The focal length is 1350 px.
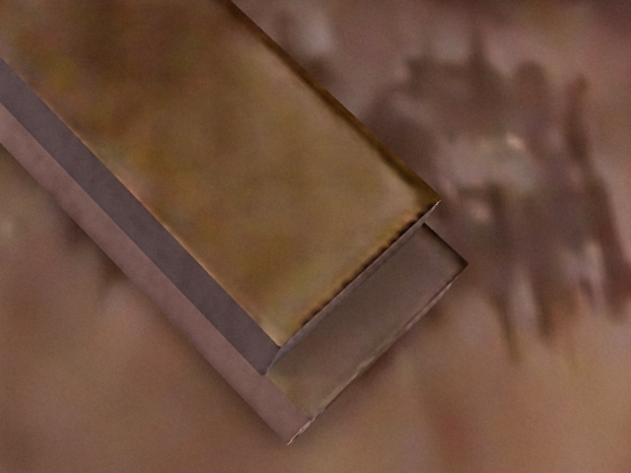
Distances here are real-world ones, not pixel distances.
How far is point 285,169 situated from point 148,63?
40mm

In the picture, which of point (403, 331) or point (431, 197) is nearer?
point (431, 197)

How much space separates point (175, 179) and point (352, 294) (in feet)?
0.162

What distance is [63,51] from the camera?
0.991ft

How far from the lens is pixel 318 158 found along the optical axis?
30.1cm

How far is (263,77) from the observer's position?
1.009ft

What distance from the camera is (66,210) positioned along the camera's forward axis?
33.2 centimetres

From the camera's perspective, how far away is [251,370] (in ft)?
0.997

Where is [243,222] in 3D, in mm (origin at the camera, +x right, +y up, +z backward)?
(-16, 3, -291)

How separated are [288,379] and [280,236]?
0.033 meters

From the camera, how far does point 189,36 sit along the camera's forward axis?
0.309 meters

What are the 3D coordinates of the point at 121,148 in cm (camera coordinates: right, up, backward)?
(-4.2, 1.9, -29.4)

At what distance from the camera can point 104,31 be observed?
306mm

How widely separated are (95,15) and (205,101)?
33 millimetres

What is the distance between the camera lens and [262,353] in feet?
0.949

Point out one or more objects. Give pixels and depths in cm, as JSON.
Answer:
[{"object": "wood offcut", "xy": [281, 209], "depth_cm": 29.4}]

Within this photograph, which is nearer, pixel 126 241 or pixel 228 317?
pixel 228 317
